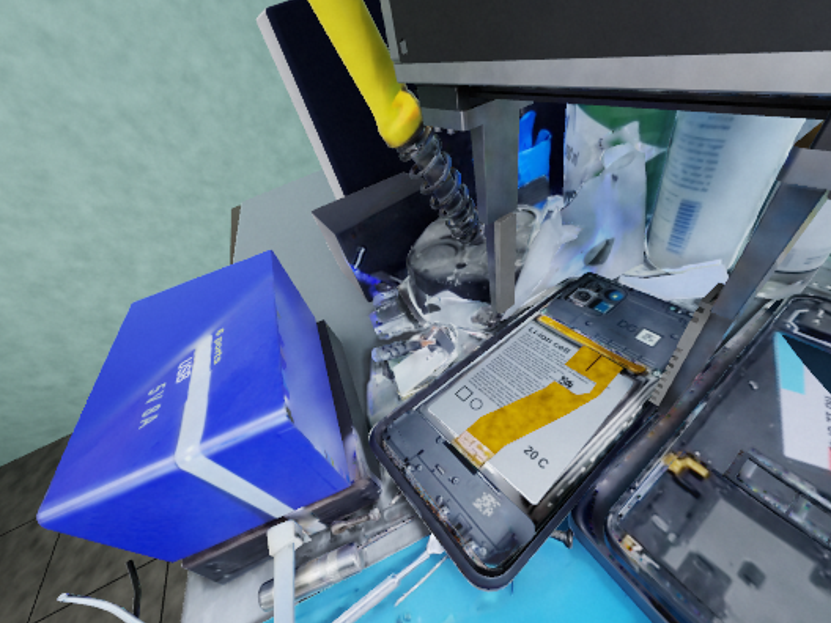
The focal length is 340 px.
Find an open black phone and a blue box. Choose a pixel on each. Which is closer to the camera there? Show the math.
Open black phone: at (619, 340), depth: about 17.4 cm
Blue box: at (184, 450), depth: about 10.7 cm
Depths: 10.7 < 17.4
Closer to the camera: blue box
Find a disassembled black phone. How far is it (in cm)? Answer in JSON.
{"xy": [751, 562], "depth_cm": 10.4}
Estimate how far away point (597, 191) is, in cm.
21.2
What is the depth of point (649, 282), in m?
0.205
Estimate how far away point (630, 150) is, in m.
0.210
